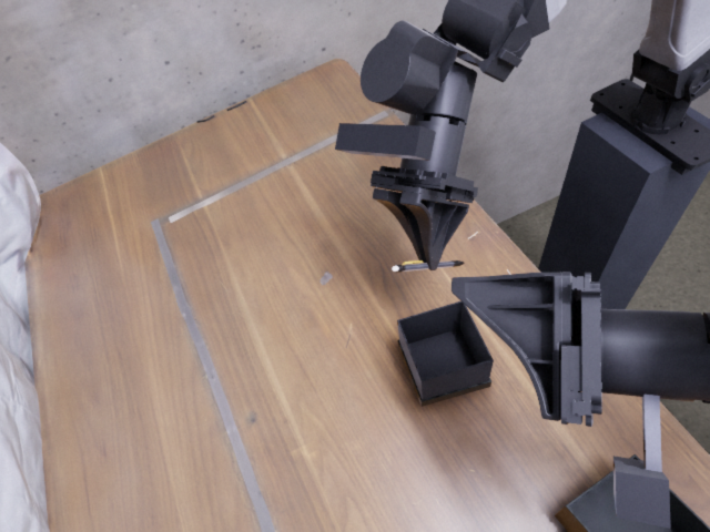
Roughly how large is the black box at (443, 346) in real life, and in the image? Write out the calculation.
True span ≈ 10.9 cm
Edge pixels: (432, 309), (458, 395)
Apparent span = √((458 − 432)² + (395 − 309)²) = 90 px
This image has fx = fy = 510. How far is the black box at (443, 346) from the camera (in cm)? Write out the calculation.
Depth = focal length × true span ÷ apparent span = 510 × 10.9 ÷ 90 = 61.8 cm
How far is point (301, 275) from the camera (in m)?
0.792
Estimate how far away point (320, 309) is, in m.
0.749
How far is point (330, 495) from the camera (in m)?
0.604
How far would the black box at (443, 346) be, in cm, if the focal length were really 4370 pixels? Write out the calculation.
Depth = focal length × true span ÷ apparent span = 4370 × 10.9 ÷ 90 = 529.3 cm
